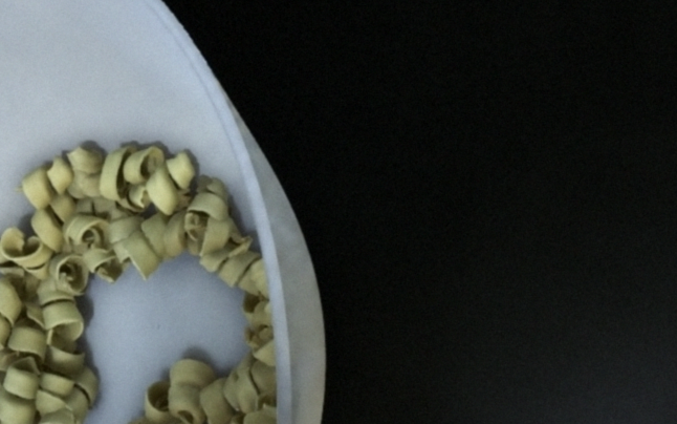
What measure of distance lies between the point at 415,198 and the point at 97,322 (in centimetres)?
17.0

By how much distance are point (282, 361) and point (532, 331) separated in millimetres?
165

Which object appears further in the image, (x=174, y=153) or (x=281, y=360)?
(x=174, y=153)

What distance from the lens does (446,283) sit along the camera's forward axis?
0.33 m

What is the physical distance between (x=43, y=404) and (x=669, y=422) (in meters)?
0.26

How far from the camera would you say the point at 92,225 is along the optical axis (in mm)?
356

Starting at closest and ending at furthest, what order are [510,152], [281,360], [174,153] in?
[281,360]
[510,152]
[174,153]

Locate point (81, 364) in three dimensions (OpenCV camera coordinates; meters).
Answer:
(-0.126, 0.075, 0.379)

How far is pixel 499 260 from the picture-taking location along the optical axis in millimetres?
322

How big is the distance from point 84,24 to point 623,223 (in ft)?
0.70

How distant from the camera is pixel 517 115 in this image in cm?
32.1

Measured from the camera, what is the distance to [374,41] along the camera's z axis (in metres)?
0.34

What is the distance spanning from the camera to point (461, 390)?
12.78 inches

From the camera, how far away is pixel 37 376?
0.36m

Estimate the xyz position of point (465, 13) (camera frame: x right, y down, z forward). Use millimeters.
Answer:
(52, -82, 330)

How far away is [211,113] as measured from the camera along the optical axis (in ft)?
0.94

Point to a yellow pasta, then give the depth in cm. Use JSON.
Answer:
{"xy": [29, 254], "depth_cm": 37.5}
